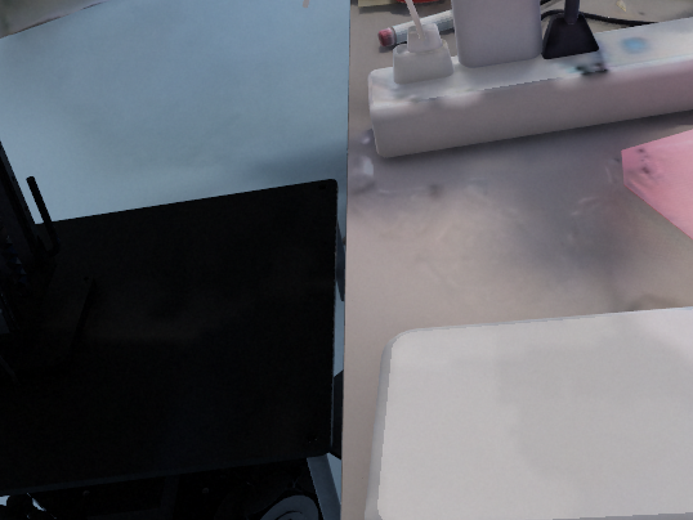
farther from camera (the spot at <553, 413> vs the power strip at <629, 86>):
power strip at <629, 86>
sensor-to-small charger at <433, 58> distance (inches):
23
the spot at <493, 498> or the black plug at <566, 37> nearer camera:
spot at <493, 498>
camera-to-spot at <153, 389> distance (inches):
43
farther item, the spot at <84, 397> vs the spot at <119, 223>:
spot at <119, 223>
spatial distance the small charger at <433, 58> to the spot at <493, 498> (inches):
13
